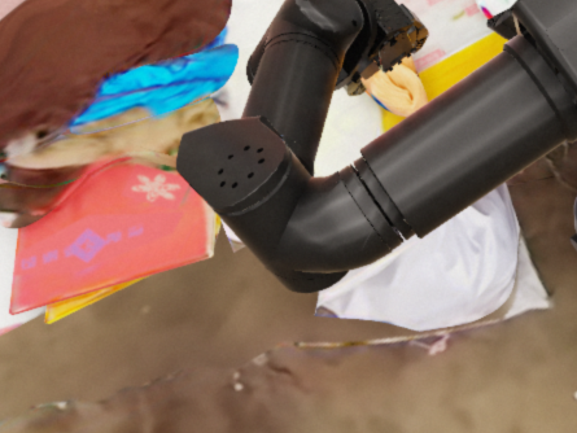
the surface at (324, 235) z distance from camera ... 0.82 metres.
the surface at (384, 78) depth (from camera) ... 1.38 metres.
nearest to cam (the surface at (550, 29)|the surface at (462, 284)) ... The surface at (550, 29).
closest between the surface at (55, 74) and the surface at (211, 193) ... The surface at (211, 193).
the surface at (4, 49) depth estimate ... 1.41 metres.
